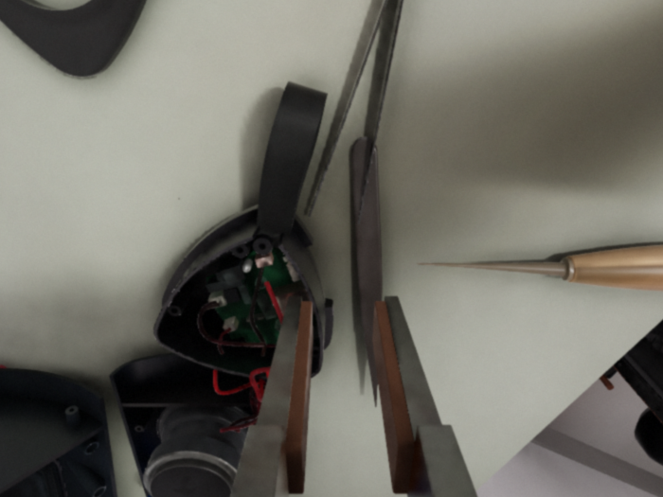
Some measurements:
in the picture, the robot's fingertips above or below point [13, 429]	above
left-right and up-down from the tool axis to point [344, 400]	3 mm right; 91 mm down
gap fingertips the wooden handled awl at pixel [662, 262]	128 mm
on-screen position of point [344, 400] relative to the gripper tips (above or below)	below
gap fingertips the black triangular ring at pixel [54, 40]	127 mm
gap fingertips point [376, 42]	92 mm
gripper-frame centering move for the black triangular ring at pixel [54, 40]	91 mm left; 74 mm up
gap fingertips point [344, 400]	105 mm
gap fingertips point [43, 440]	162 mm
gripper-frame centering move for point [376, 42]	12 mm right; 74 mm up
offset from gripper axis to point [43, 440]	133 mm left; 88 mm down
